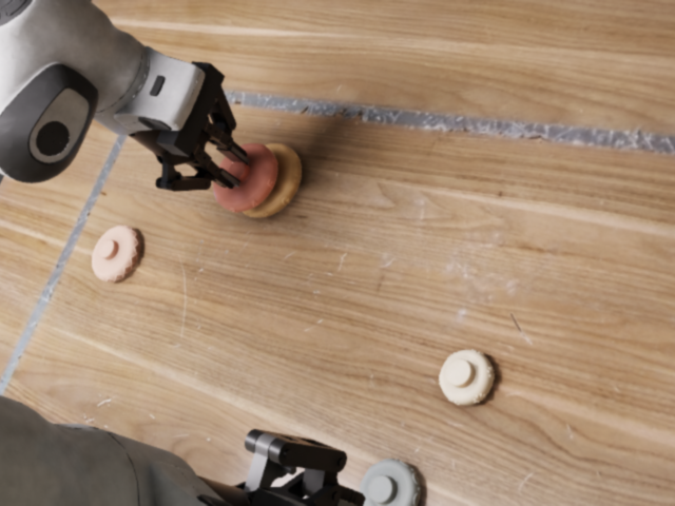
Distance of the point at (226, 274) from the lens? I need it in mm. Digits only. -> 1116
Compute the norm of the vector from the point at (332, 110) to the point at (381, 40). I need it in mm. Digits only. -> 100
Depth of the point at (223, 329) from the viewer? I need it in mm. Digits only. -> 1087
